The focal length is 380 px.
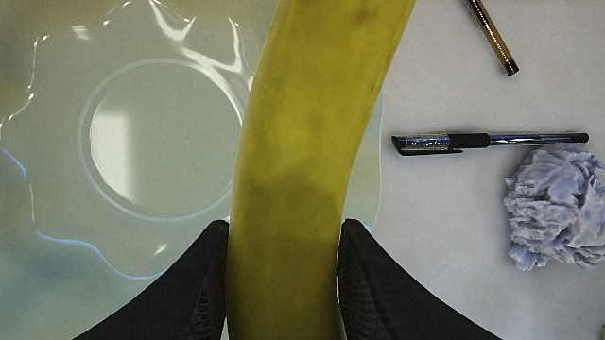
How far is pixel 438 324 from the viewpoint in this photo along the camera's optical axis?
0.066 metres

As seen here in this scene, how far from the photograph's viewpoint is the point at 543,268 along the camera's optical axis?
273 mm

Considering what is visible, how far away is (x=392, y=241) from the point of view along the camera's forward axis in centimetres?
24.6

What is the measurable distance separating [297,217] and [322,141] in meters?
0.020

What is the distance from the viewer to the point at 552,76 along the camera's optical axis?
27.0 centimetres

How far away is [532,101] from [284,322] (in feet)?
0.840

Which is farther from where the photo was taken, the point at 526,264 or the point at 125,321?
the point at 526,264

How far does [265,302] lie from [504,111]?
237 millimetres

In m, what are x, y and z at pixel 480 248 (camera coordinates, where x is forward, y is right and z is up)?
(0.261, 0.124, -0.055)

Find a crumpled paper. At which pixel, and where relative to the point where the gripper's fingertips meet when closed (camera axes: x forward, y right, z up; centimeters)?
(558, 214), offset (11.3, 16.4, -0.4)

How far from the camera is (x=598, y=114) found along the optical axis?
0.280 metres

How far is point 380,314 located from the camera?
2.73 inches

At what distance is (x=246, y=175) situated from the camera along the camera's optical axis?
0.093 metres

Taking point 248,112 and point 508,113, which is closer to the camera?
point 248,112

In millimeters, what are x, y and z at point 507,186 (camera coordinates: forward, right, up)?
(264, 144, -12)

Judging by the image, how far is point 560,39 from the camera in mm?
271

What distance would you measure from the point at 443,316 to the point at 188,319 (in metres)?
0.046

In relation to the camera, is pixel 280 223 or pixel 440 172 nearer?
pixel 280 223

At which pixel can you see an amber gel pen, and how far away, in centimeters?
[492, 39], 25.0 centimeters
